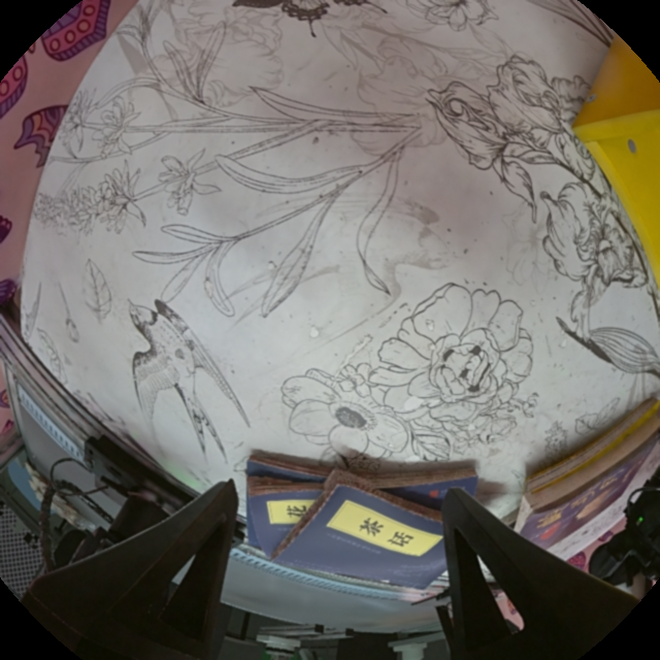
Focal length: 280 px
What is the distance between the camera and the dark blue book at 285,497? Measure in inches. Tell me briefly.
Looks like 7.4 inches.
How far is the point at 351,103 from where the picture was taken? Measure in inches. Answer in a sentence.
The depth is 4.4 inches.
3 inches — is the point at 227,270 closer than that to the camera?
no
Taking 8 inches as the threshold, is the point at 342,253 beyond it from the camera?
no
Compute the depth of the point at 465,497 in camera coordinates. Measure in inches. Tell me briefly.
Maybe 3.0 inches.
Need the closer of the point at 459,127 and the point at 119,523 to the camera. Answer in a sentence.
It's the point at 459,127.
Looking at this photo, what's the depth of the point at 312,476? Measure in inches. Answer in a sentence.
I'd estimate 7.6 inches.
